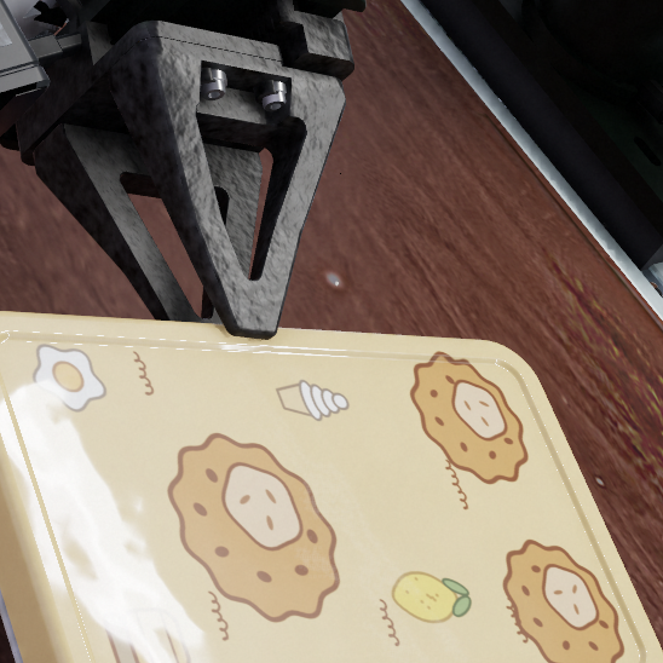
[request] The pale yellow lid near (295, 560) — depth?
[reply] 598 millimeters
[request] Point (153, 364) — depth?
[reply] 613 millimeters
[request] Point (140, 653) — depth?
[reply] 552 millimeters
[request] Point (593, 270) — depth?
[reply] 919 millimeters
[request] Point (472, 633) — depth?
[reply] 617 millimeters
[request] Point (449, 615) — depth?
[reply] 617 millimeters
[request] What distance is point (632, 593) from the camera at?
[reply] 661 millimeters
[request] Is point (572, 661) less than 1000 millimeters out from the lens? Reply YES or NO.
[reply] YES
